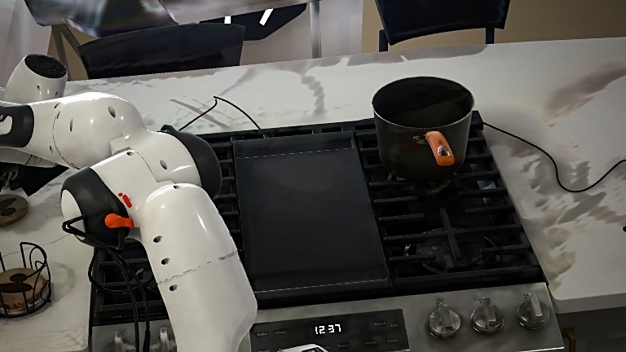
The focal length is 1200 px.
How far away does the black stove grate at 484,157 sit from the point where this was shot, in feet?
7.6 ft.
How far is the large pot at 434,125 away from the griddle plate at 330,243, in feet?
1.3 ft.
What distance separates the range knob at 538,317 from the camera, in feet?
6.3 ft.
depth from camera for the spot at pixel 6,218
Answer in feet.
7.3 ft.
